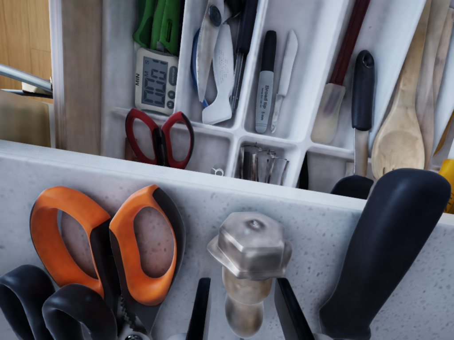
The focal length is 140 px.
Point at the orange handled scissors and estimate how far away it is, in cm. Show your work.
Pixel: (118, 270)
Edge pixels: (43, 264), (182, 261)
Size in pixels = √((182 - 43)² + (264 - 261)²) = 139 px
Physical size ≈ 8.9 cm
Distance = focal length × physical size / size in pixels = 140 × 8.9 / 139 = 9.0 cm
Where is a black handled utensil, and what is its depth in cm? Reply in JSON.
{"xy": [358, 186], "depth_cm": 20.2}
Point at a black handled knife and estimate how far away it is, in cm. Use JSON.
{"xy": [376, 239], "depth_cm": 8.2}
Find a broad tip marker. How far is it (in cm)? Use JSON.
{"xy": [266, 62], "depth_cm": 20.0}
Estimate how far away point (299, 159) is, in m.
0.20
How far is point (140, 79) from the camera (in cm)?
20.0
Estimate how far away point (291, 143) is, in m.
0.20
